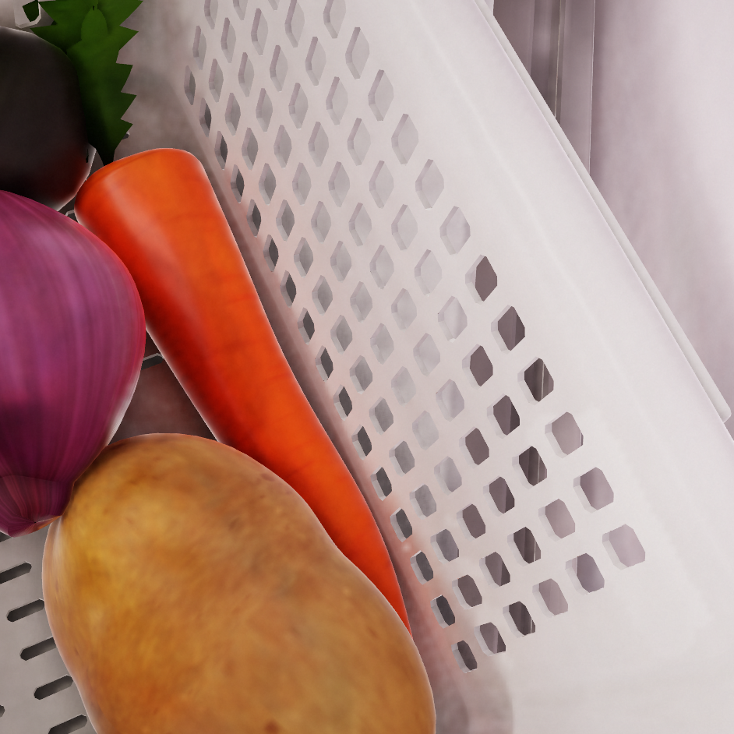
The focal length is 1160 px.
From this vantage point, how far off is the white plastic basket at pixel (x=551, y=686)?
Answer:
~0.217 meters
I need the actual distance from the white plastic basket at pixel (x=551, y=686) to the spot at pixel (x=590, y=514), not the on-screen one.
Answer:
~0.043 meters
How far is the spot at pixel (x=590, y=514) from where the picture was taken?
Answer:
~0.192 meters
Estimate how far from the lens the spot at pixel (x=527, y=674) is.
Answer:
~0.224 meters
